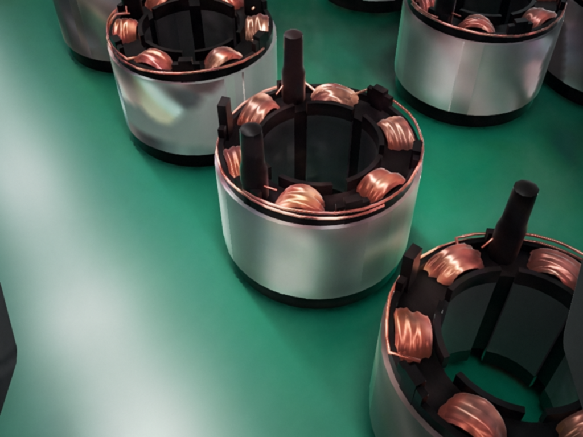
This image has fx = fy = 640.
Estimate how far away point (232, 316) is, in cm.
15.9
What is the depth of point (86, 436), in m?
0.138
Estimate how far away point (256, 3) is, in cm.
19.0
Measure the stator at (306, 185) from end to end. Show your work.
Physical size: about 5.8 cm
Endpoints: (244, 279), (374, 85)
Apparent size = sqrt((374 - 244)^2 + (279 - 85)^2) = 234 px
